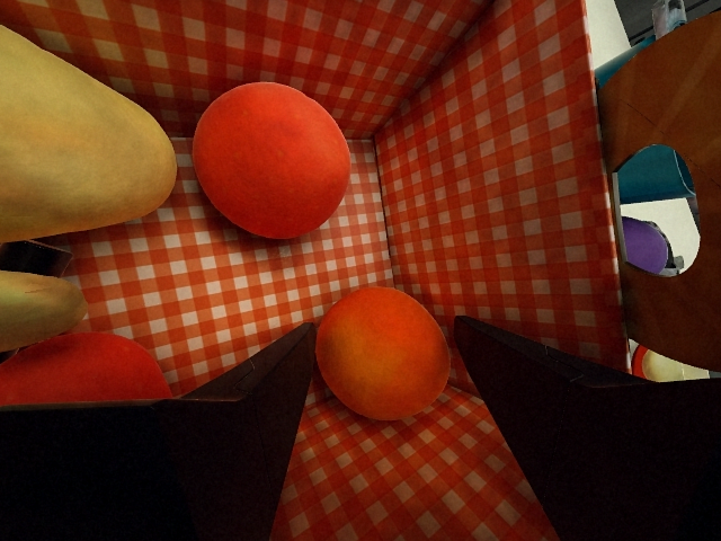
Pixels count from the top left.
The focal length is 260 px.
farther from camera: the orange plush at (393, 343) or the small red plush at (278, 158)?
The orange plush
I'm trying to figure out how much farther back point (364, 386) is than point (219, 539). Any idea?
Approx. 2.0 inches
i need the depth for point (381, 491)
Approx. 3.3 inches
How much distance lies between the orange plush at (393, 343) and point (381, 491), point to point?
Approx. 1.9 inches
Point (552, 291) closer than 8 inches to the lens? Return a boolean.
True
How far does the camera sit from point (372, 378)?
Approx. 3.7 inches
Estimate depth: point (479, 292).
Approx. 4.3 inches
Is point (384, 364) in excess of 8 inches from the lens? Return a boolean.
False
